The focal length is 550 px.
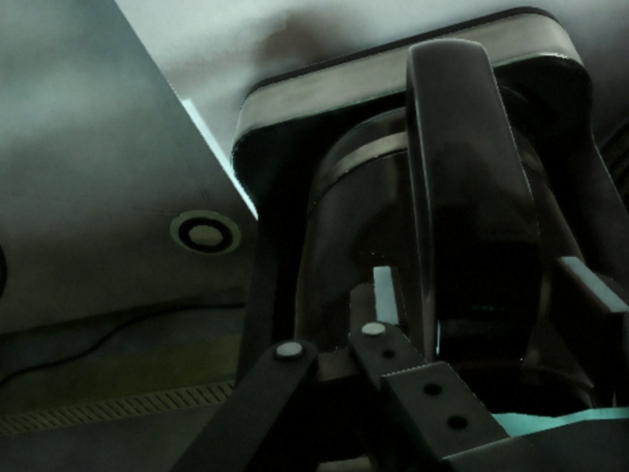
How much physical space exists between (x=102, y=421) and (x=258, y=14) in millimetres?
563

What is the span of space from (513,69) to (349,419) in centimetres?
20.9

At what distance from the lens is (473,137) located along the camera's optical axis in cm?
16.8

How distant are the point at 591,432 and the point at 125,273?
26.88 inches

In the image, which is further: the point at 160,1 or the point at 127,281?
the point at 127,281

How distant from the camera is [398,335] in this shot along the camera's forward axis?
0.392 ft

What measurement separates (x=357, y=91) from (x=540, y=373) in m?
0.167

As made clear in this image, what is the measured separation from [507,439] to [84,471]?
707mm

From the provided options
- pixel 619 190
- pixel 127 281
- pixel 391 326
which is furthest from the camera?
pixel 127 281

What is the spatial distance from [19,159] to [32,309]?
28.5 cm

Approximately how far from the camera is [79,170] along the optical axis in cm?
57.7

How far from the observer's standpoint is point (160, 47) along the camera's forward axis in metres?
0.318

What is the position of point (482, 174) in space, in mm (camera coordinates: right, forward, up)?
(50, 159, 18)

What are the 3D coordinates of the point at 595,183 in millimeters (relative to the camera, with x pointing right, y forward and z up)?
(144, 266, 27)

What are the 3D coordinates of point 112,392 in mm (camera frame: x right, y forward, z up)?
(-224, 643, -174)

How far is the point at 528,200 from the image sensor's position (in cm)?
15.2

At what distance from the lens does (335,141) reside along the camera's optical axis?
0.997 ft

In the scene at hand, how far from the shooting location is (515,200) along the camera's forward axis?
0.499 feet

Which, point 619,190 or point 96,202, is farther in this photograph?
point 96,202

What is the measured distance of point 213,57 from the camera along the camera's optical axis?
0.321 m

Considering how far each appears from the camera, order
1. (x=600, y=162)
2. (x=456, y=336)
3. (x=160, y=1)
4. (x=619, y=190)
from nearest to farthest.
(x=456, y=336) → (x=600, y=162) → (x=160, y=1) → (x=619, y=190)

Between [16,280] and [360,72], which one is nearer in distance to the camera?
[360,72]

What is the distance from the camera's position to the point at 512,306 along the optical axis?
0.498ft
